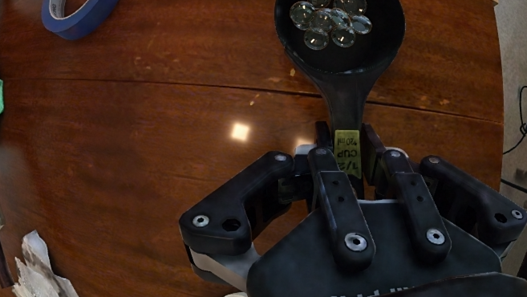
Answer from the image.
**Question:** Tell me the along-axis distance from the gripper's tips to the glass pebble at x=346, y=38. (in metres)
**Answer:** About 0.041 metres, forward only.

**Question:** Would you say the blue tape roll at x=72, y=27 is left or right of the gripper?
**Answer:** Left, no doubt.

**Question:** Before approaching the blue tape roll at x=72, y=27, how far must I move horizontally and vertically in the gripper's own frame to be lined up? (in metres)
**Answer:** It's 0.243 metres left and 0.081 metres up.

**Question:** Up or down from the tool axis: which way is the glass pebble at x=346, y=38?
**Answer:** You'd move up.

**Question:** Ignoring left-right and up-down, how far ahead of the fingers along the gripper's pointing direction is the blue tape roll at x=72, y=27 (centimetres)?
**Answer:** Approx. 6.6 centimetres.

